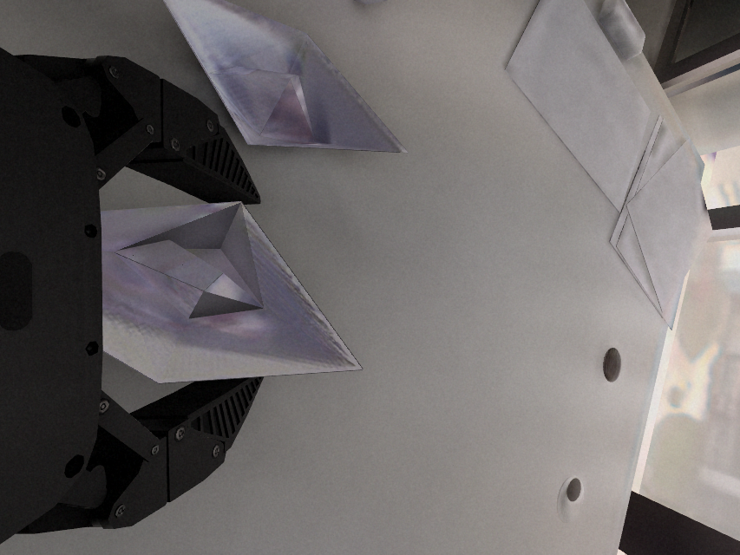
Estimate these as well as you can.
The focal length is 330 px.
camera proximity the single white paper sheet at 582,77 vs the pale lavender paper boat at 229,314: the pale lavender paper boat
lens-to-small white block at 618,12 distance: 18.1in
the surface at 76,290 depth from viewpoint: 2.7in
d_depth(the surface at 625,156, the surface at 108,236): 13.2in
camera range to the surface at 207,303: 7.0in
